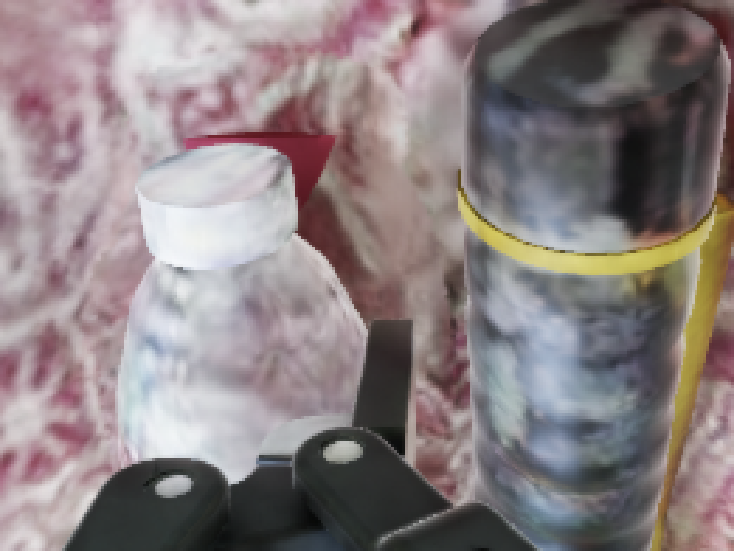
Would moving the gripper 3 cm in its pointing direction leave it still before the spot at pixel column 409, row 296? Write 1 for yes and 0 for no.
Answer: 1
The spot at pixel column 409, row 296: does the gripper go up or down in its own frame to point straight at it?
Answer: down
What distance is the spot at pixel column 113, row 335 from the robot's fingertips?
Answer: 12.4 cm
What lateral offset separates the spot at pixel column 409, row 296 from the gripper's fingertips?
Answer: 3.9 cm left
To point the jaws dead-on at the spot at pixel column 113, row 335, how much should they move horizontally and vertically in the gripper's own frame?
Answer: 10.8 cm left, then 2.1 cm down
